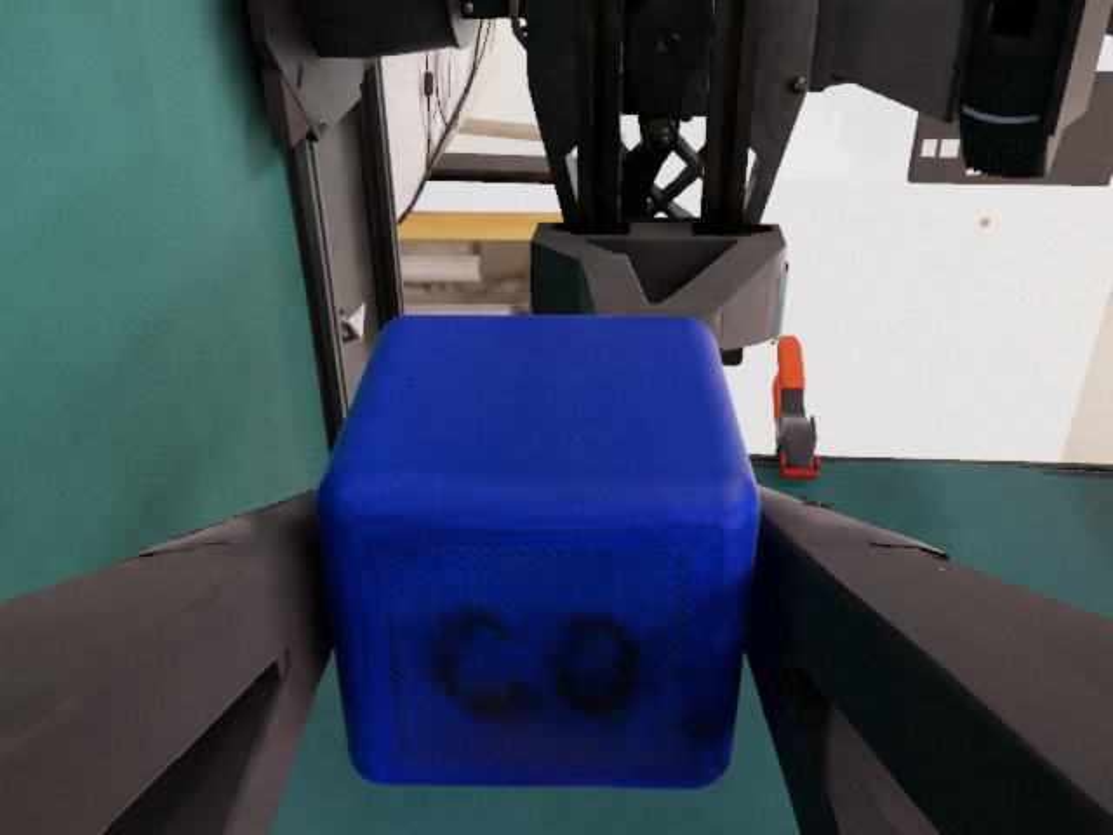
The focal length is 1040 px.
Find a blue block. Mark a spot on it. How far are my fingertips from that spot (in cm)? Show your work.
Where the fingertips would meet: at (538, 548), depth ≈ 11.9 cm
Blue block: at (536, 632), depth ≈ 9.7 cm
Ahead = object depth - fingertip depth = 9.7 - 11.9 = -2.2 cm
Right of the fingertips ≈ 0.0 cm
Down from the fingertips ≈ 0.5 cm
Total distance = sqrt(ahead^2 + right^2 + down^2) = sqrt((-2.2)^2 + 0.0^2 + 0.5^2) = 2.3 cm
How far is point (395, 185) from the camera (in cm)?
99.7
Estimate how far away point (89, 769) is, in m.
0.064
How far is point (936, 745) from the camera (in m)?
0.066
